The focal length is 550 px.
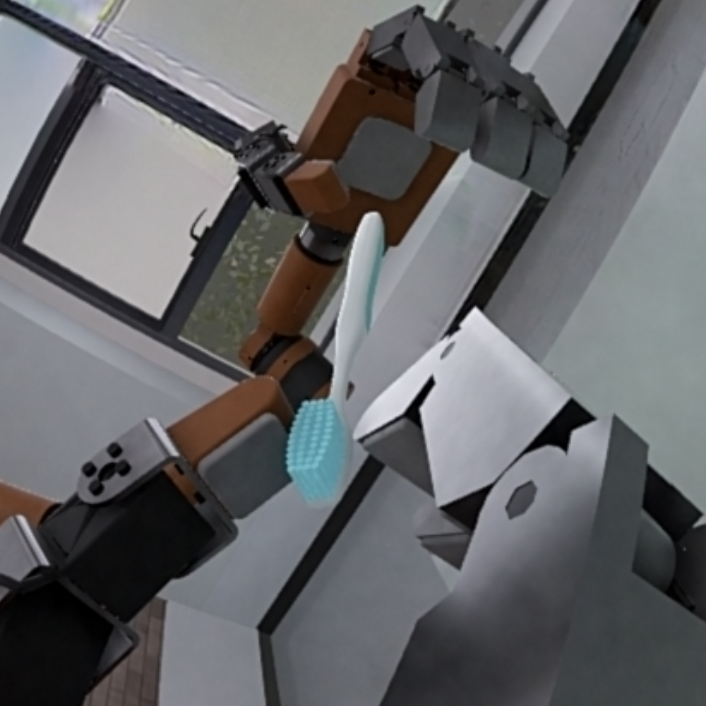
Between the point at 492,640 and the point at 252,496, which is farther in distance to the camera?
the point at 252,496

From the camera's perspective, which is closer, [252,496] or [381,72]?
[252,496]

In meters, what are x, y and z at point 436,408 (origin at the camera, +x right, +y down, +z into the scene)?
(0.015, 0.010, 0.101)

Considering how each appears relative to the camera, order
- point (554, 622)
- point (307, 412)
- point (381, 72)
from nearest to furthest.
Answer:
point (554, 622) < point (307, 412) < point (381, 72)

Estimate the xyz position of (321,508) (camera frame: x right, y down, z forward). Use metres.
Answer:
(-0.008, 0.039, 0.135)

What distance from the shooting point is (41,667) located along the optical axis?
0.103 metres

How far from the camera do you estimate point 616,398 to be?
0.410 m

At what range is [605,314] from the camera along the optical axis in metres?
0.466

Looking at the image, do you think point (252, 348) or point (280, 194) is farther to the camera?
point (252, 348)

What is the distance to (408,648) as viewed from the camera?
56mm

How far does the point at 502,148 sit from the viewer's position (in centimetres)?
28.1

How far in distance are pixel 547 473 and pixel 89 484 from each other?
10.8cm

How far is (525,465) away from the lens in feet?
0.202

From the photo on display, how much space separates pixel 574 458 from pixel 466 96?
0.867 feet

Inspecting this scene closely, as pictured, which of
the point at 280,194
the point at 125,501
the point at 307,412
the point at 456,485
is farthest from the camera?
the point at 280,194

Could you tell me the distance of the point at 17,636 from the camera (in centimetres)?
9.9

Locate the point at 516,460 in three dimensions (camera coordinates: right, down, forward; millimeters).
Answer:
(20, 13, 64)

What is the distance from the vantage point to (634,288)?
44.4 centimetres

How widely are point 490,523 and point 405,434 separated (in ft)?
0.209

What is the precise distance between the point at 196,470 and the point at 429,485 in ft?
0.191

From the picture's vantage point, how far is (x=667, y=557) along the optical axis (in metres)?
0.055

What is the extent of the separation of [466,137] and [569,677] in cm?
27.9
